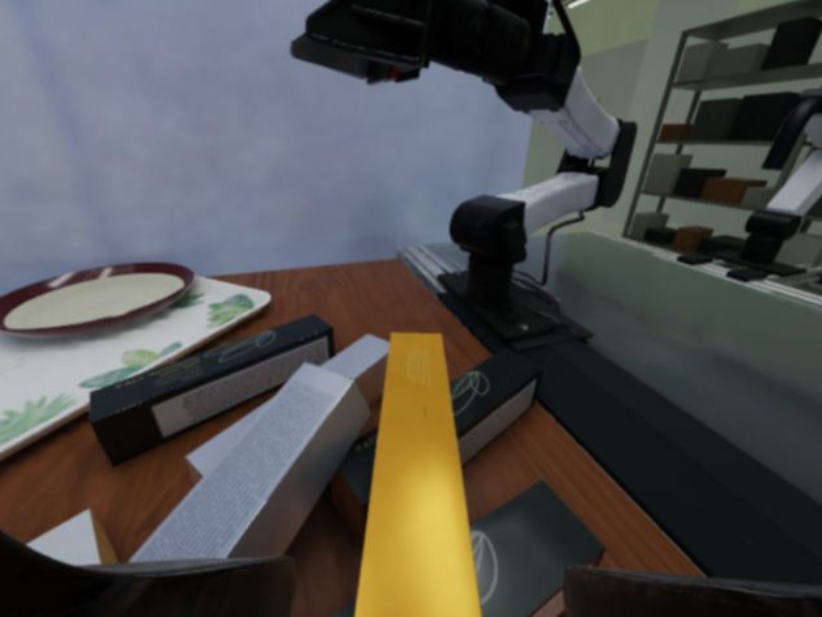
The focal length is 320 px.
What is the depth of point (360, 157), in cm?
61.3
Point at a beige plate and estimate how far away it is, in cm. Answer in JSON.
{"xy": [86, 300], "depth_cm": 43.7}
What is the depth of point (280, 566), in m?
0.082
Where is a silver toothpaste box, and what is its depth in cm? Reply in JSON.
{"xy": [246, 522], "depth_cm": 13.8}
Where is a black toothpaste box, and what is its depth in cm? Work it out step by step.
Pixel: (220, 379)
Edge pixels: (200, 352), (229, 412)
Apparent size = √((229 − 200)² + (412 − 352)²) = 67 px
Actual size ≈ 5.7 cm
Depth = focal length × actual size ÷ apparent size = 320 × 5.7 ÷ 67 = 27.2 cm
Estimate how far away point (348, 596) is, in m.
0.168
